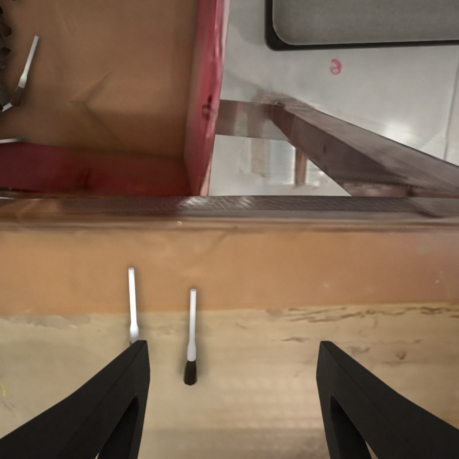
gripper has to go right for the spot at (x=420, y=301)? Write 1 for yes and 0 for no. 1
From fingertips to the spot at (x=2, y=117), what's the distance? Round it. ~0.31 m
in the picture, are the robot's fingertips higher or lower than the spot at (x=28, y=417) higher
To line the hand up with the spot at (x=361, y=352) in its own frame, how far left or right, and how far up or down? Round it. right: 0.07 m, down: 0.06 m
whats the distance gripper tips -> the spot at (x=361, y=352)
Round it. ~0.12 m
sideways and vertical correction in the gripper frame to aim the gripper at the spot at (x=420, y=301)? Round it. right: 0.09 m, down: 0.03 m
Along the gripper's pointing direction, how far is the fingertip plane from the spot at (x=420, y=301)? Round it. ~0.07 m
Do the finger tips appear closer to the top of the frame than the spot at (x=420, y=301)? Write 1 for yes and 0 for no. 0
